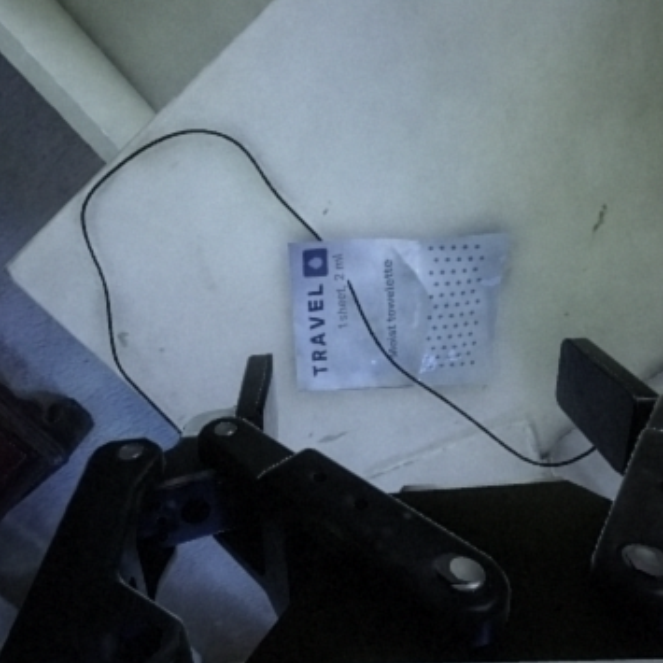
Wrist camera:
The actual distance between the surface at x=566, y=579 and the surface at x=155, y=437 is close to 1.015 meters.
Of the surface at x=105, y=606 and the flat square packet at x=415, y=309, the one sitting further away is the flat square packet at x=415, y=309.
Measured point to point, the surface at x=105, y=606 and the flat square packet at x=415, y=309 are 0.146 meters apart.
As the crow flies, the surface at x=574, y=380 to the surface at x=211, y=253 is 0.125 meters.
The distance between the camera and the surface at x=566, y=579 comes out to 0.077 meters.
